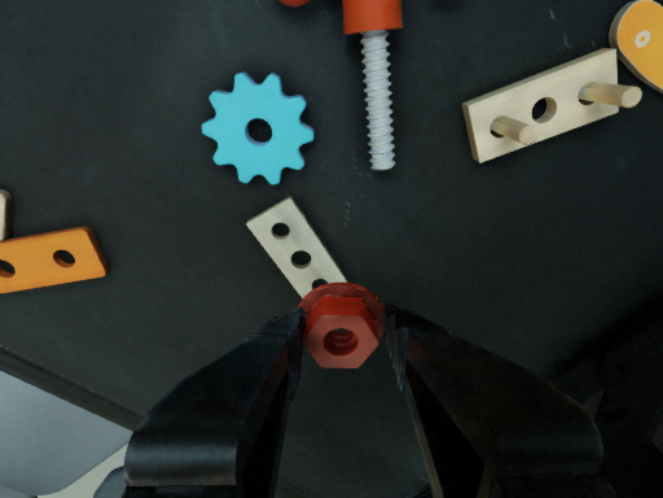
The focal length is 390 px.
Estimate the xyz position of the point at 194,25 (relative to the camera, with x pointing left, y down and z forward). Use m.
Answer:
(0.062, -0.102, 0.178)

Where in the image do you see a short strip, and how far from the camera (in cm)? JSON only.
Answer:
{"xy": [311, 271], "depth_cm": 23.3}

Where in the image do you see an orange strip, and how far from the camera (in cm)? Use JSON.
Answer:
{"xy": [30, 269], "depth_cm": 22.4}

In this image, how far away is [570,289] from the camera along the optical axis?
0.825 ft

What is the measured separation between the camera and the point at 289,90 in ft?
0.63

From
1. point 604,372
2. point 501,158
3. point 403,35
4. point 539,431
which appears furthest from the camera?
point 604,372

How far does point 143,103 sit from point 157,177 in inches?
1.47

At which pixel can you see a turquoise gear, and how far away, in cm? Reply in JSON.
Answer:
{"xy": [236, 153], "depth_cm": 19.5}

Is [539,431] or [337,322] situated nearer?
[539,431]

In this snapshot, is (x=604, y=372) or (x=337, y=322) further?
(x=604, y=372)

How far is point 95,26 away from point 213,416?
7.41 inches

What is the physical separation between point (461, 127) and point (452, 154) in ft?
0.05

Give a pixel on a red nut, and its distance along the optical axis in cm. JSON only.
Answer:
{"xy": [347, 305], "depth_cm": 13.7}

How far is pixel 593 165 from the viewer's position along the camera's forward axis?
215mm

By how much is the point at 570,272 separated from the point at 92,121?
11.27 inches

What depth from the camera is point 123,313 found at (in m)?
0.25

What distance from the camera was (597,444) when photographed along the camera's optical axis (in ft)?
0.22

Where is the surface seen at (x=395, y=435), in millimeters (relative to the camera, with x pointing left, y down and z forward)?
(-51, 147, 309)

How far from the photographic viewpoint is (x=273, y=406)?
0.12 m

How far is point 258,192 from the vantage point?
0.21 metres

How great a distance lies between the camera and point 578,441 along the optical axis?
6.8 centimetres
